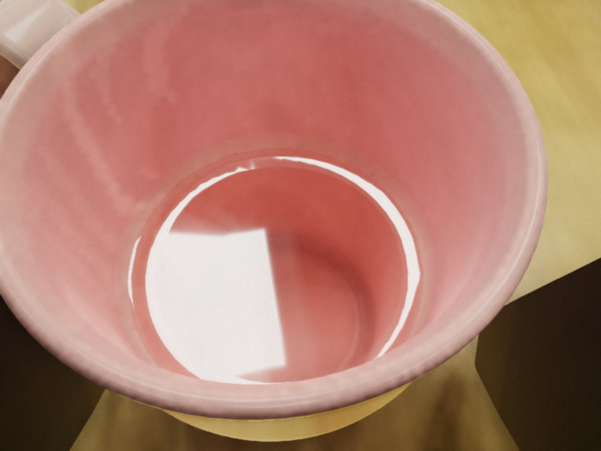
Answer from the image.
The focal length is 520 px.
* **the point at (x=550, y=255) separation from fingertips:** 7 cm
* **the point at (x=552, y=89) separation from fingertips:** 11 cm
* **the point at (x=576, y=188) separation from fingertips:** 8 cm
